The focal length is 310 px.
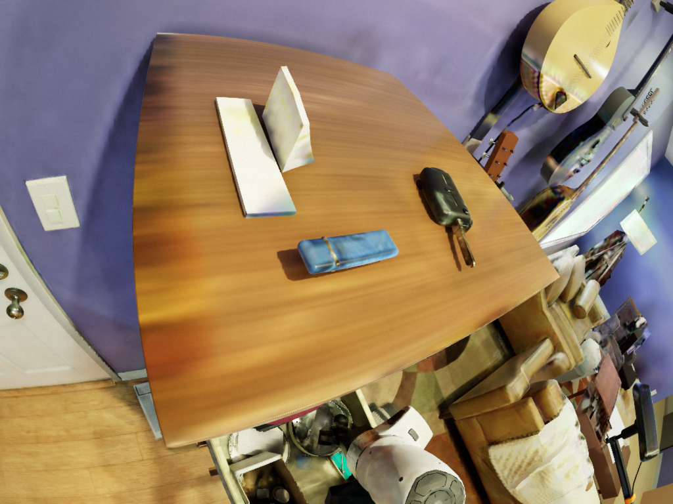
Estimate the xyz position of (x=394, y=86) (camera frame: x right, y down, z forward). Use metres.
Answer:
(0.087, -0.246, 0.408)

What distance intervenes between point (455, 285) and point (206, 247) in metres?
0.15

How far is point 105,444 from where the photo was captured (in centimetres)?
93.8

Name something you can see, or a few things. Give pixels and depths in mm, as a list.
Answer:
- small white card (294, 148): 172 mm
- guitar (507, 142): 606 mm
- blue lighter (363, 243): 154 mm
- black flip key (455, 214): 215 mm
- white stationery (265, 199): 161 mm

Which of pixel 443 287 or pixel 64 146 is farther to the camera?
pixel 64 146

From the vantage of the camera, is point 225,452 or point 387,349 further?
point 225,452

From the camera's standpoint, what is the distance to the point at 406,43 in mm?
415

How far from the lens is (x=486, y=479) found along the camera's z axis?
1.30 metres

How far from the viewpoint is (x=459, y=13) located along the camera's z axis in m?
0.38

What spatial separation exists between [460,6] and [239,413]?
0.59 meters

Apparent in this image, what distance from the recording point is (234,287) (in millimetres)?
128

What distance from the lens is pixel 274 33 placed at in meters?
0.33

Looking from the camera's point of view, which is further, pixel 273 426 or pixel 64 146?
pixel 273 426

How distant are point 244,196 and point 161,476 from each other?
5.017 feet

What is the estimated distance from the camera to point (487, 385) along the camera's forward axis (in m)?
1.52

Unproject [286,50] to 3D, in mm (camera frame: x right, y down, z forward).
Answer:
(-65, -263, 339)

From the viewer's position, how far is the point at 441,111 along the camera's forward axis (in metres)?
0.59

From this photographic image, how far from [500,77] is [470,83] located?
0.09 m
